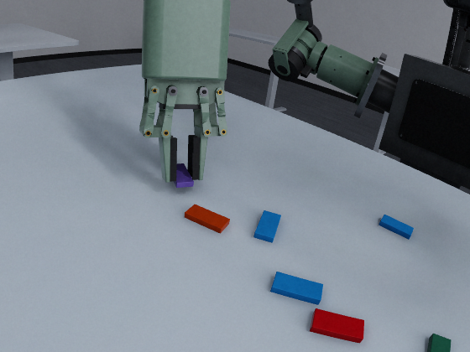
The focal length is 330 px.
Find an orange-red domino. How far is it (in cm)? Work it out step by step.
Location: (207, 214)
Edge pixels: (187, 209), (226, 227)
Size in the image = √((226 - 187)² + (227 - 209)²) = 43 px
Physical size ≈ 4.6 cm
Depth = focal length · physical size / size in the image = 330 · 4.6 / 43 = 35.3 cm
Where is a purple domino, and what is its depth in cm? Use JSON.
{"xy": [181, 178], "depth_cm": 37.2}
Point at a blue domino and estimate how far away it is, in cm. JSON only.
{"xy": [296, 285], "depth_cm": 25.2}
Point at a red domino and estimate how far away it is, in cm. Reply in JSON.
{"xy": [349, 331], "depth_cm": 20.6}
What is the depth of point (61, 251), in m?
0.262
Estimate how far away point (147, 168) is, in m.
0.425
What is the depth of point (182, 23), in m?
0.327
